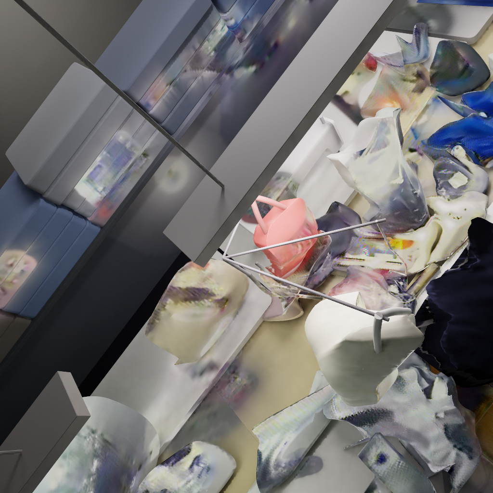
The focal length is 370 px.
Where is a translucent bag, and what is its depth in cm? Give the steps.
Pixel: (399, 204)
Edge pixels: (360, 121), (393, 233)
Apparent span = sqrt((393 - 360)**2 + (233 - 121)**2) = 117 px
Actual span ~ 45.5 cm
Depth = focal length * actual span / apparent span = 370 * 45.5 / 117 = 143.9 cm
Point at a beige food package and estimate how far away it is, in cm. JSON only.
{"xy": [218, 300], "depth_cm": 155.8}
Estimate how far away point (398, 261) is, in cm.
140.6
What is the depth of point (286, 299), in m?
1.427
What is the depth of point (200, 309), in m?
1.538
